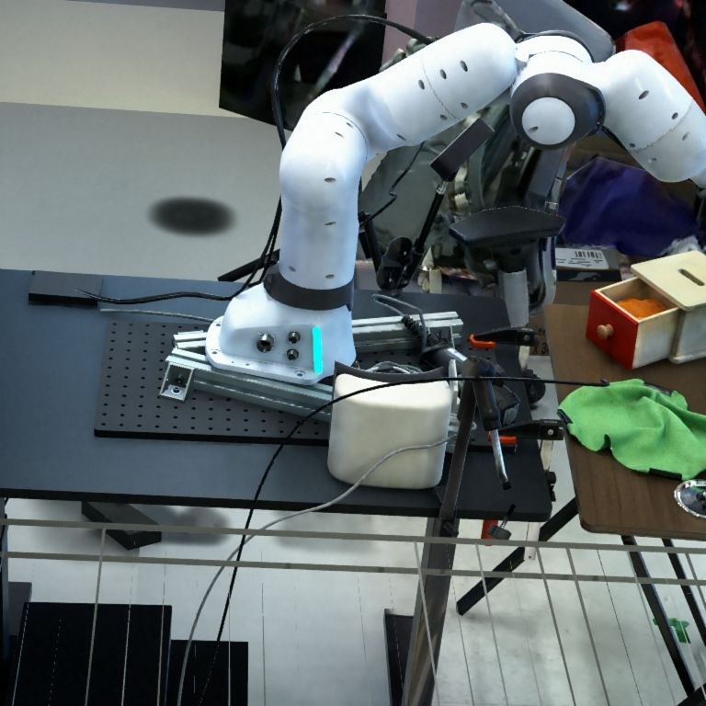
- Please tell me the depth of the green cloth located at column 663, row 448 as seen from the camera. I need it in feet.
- From where the picture was taken, the green cloth located at column 663, row 448 is about 8.8ft away.
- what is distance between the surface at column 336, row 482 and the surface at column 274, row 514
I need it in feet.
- The surface at column 336, row 482 and the surface at column 274, row 514 are 3.9ft apart.
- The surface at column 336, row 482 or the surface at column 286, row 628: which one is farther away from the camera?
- Measured from the camera, the farther of the surface at column 336, row 482 and the surface at column 286, row 628 is the surface at column 286, row 628.
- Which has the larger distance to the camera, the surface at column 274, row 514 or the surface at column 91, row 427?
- Given the surface at column 274, row 514 and the surface at column 91, row 427, the farther one from the lens is the surface at column 274, row 514.
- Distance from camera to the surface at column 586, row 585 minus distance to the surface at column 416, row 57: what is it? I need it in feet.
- The additional distance from the camera to the surface at column 586, row 585, beyond the surface at column 416, row 57, is 3.8ft.
